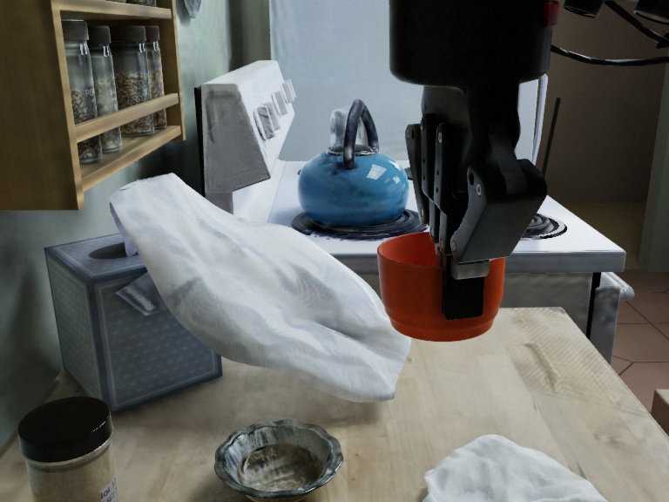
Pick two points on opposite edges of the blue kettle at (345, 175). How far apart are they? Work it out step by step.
Real span ≈ 16.7 cm
Endpoints: (299, 203), (385, 153)
Span in pixels = √((385 − 299)² + (203 − 153)²) = 99 px
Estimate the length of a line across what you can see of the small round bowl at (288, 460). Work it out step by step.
Real span ≈ 8.9 cm
Endpoints: (215, 460), (342, 460)
Span in pixels = 342 − 215 = 127 px
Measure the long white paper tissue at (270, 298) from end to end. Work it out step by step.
Real span ≈ 27.6 cm
Endpoints: (117, 227), (405, 361)
Span in pixels = √((405 − 117)² + (361 − 227)²) = 318 px
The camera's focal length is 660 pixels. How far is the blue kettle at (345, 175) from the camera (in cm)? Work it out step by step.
Depth = focal length × real span / span in pixels = 660 × 16.7 / 99 = 111.3 cm
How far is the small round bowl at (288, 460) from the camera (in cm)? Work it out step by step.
Depth = focal length × real span / span in pixels = 660 × 8.9 / 127 = 46.3 cm
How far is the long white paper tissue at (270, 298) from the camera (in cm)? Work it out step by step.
Depth = focal length × real span / span in pixels = 660 × 27.6 / 318 = 57.3 cm
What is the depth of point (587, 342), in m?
0.69
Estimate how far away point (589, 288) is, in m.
0.99
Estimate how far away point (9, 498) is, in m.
0.47
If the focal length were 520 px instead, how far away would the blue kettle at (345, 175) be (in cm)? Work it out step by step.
Depth = focal length × real span / span in pixels = 520 × 16.7 / 99 = 87.7 cm
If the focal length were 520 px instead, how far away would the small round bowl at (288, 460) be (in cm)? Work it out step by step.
Depth = focal length × real span / span in pixels = 520 × 8.9 / 127 = 36.4 cm
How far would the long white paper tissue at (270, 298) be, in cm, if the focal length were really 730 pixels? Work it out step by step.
Depth = focal length × real span / span in pixels = 730 × 27.6 / 318 = 63.4 cm
